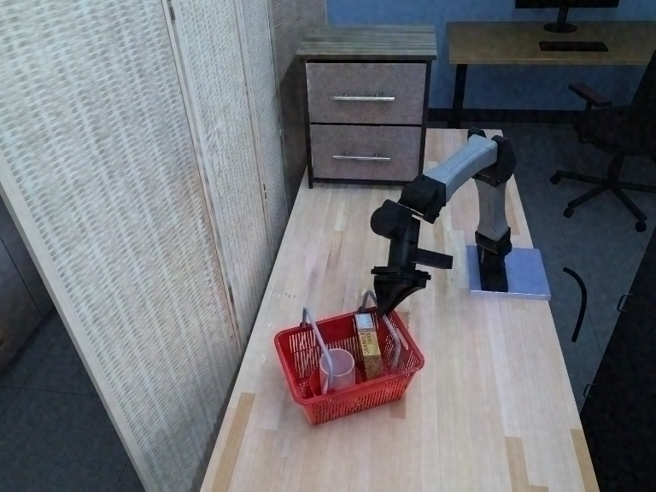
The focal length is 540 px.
Query: Depth estimate for the red basket at (338, 330), please. Report lengths in meters. Tell me briefly.
Result: It's about 1.23 metres away.
Query: Depth estimate for the spot at (567, 256), please. Report lengths in meters. Tell me briefly.
Result: It's about 2.77 metres away.
Query: Depth estimate for the brown drawer chest at (386, 76), please. Report lengths in meters. Tell me briefly.
Result: It's about 1.63 metres away.
Query: Depth estimate for the spot at (373, 405), please. Report lengths in meters. Tell me briefly.
Result: It's about 1.17 metres away.
Query: Depth estimate for the spot at (479, 138), please. Report lengths in meters. Tell me briefly.
Result: It's about 1.17 metres away.
Query: Depth estimate for the spot at (336, 137), please. Report lengths in meters. Tell me briefly.
Result: It's about 1.79 metres away.
